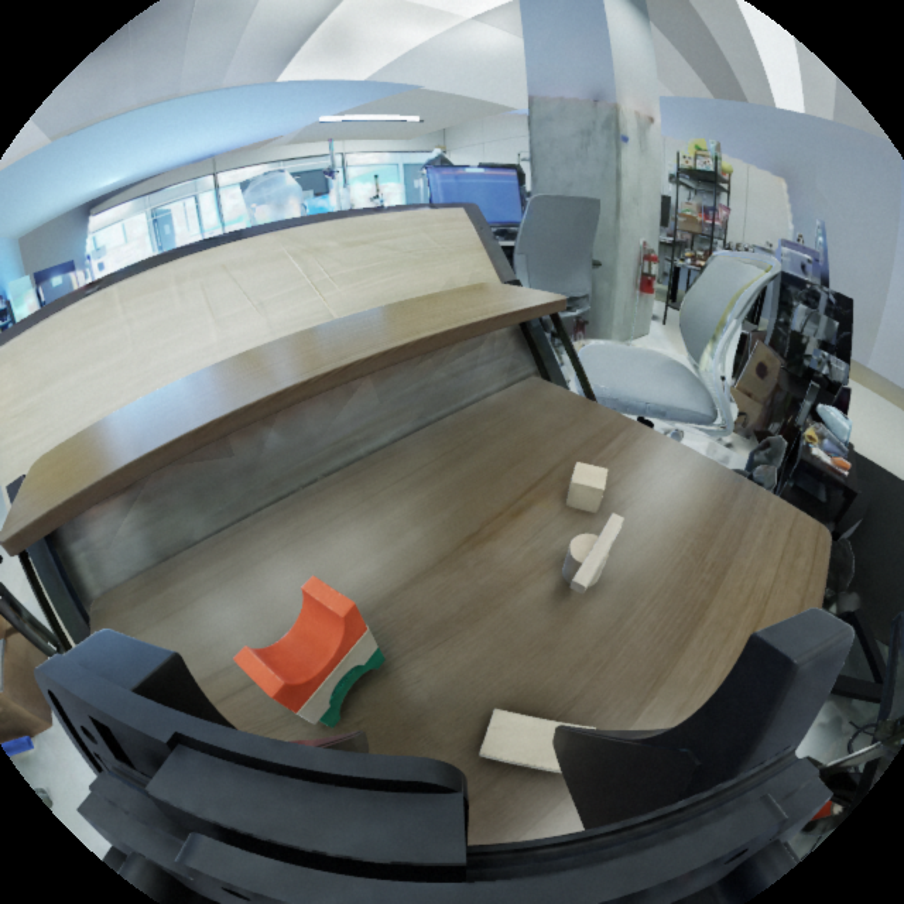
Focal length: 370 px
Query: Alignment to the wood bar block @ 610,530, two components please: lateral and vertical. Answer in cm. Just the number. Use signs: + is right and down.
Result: 11.0, -4.5
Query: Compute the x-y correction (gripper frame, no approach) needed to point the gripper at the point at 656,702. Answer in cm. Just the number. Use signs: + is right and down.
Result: 12.5, 4.9
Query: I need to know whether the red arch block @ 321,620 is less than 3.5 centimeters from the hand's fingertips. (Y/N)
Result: N
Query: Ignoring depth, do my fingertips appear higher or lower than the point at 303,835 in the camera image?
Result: higher
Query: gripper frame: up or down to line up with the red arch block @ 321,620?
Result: up
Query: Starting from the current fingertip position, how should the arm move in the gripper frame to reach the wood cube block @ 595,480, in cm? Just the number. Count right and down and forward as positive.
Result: 12.0, -7.0, 19.1
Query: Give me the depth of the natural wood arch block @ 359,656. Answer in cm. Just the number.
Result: 17.5
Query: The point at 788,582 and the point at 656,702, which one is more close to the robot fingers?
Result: point at 656,702
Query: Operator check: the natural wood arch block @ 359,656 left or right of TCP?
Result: left
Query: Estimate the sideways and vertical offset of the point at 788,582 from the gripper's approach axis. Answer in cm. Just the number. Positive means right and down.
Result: 29.0, 1.0
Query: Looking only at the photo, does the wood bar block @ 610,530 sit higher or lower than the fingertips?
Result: higher
